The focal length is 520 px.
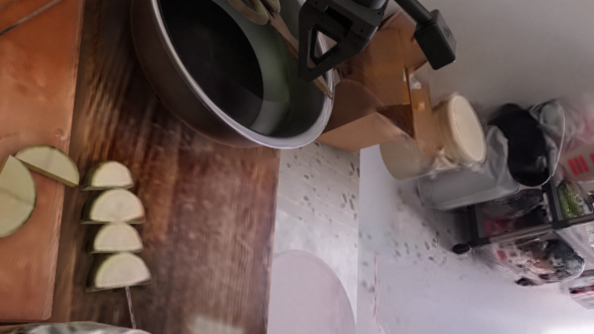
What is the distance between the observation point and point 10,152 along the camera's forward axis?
0.386 metres

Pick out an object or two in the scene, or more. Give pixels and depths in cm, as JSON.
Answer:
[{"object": "single skewer", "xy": [19, 22], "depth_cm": 41.8}, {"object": "small gourd slice", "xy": [43, 157], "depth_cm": 39.5}, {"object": "scissors", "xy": [261, 13], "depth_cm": 49.1}, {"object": "gourd skewer", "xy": [108, 204], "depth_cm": 44.4}]

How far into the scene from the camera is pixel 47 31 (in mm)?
438

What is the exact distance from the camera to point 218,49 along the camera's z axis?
625mm

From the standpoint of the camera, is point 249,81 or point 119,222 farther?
point 249,81

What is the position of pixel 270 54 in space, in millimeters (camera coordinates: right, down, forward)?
(-35, -148, 680)

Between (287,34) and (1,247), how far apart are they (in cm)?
31.3

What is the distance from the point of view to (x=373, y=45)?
6.112 ft

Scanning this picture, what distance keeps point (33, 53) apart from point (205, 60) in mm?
212

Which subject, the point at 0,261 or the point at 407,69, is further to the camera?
the point at 407,69

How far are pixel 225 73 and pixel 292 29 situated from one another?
11.3cm

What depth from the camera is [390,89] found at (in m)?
1.806

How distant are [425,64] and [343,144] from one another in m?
0.444

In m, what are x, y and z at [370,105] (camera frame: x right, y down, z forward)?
(0.261, -0.218, 1.837)

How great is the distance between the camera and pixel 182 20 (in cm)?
59.3

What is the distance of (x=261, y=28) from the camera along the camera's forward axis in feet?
2.218

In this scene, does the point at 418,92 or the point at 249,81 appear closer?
the point at 249,81

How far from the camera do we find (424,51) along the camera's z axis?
46.5 cm
